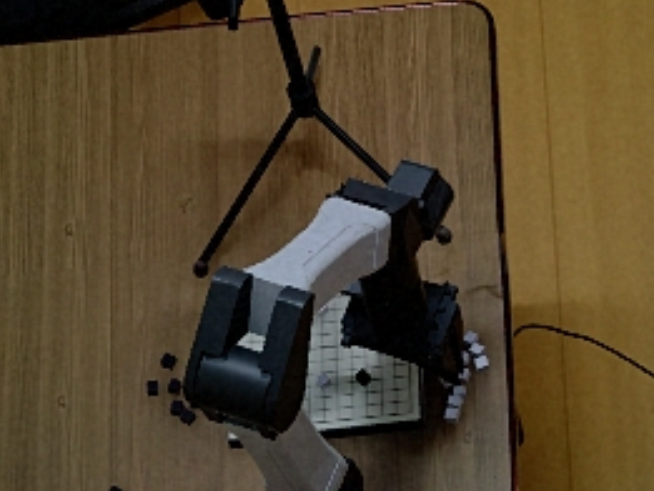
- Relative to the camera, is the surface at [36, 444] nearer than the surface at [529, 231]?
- yes
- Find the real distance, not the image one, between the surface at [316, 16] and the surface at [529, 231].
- approx. 79 cm
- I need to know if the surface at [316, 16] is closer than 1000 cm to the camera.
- yes
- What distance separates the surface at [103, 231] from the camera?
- approx. 449 cm
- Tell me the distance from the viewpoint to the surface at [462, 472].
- approx. 427 cm
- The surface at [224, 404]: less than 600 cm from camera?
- yes
